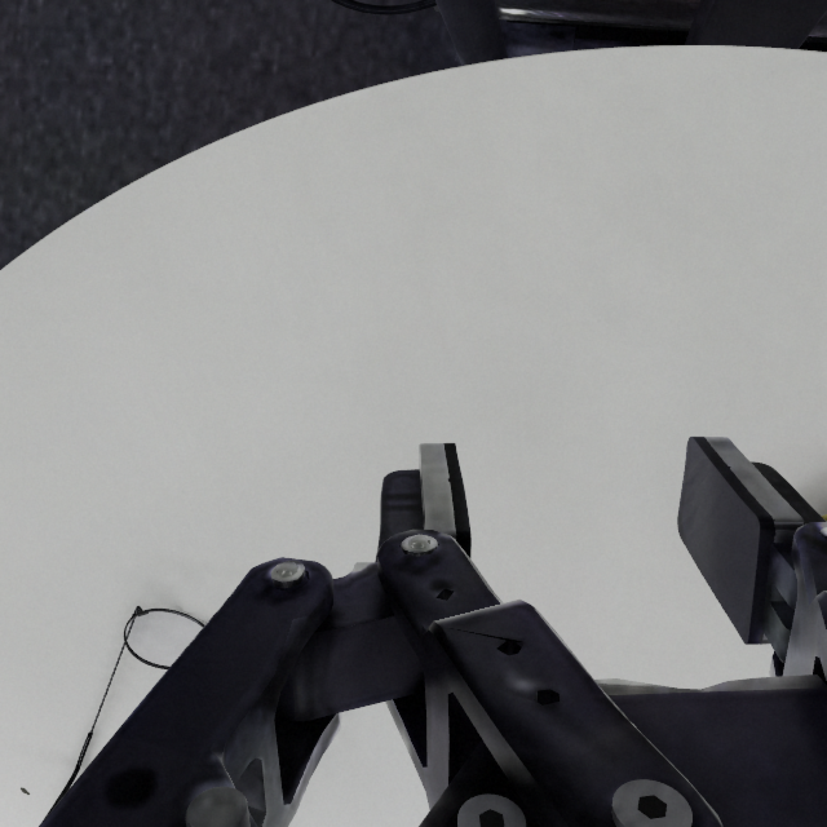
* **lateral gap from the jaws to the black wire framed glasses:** 6.0 inches left
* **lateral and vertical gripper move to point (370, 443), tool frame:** 1.9 inches left, 4.2 inches down
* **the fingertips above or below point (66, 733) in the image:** above
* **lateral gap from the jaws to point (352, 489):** 2.3 inches left
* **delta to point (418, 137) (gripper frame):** 0.9 inches left, 1.7 inches up, 12.1 inches forward
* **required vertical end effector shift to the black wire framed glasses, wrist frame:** 8.0 inches down
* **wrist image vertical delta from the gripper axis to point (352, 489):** 5.2 inches down
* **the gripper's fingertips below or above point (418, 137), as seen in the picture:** below
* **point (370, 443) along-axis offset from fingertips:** 10.4 inches
